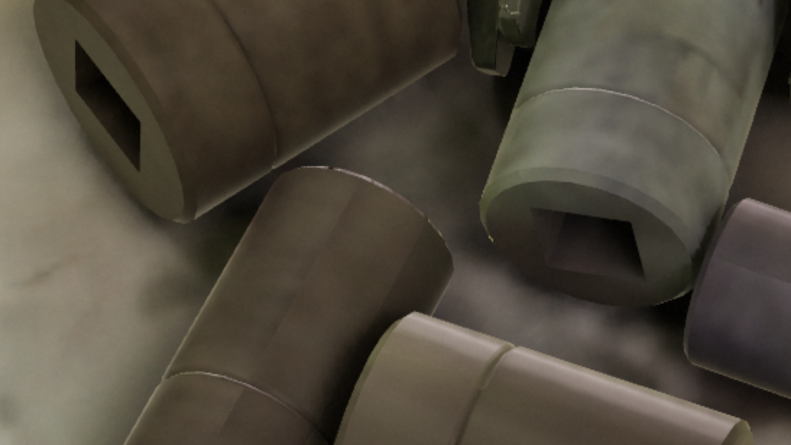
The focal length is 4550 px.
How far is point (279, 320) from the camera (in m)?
0.482
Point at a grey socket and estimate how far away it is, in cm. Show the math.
Location: (618, 75)
Opposite edges: (528, 67), (744, 144)
Size in pixels = sqrt((744 - 528)**2 + (144 - 67)**2) = 229 px
Physical size ~ 2.5 cm
Distance from the camera = focal length * physical size / size in pixels = 4550 * 2.5 / 229 = 49.7 cm
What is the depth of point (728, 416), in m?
0.468
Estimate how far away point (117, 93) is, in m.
0.515
